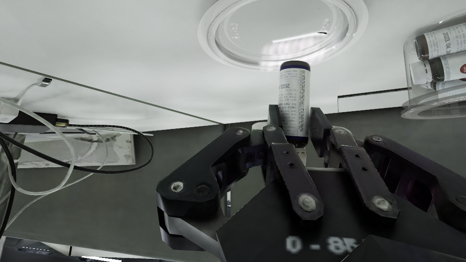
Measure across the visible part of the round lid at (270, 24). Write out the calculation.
Real size: about 12.4 cm
Endpoints: (197, 37), (367, 8)
Size in pixels = sqrt((367 - 197)^2 + (37 - 8)^2) = 172 px
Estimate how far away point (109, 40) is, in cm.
19.9
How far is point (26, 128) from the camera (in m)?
0.473
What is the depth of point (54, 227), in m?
0.877
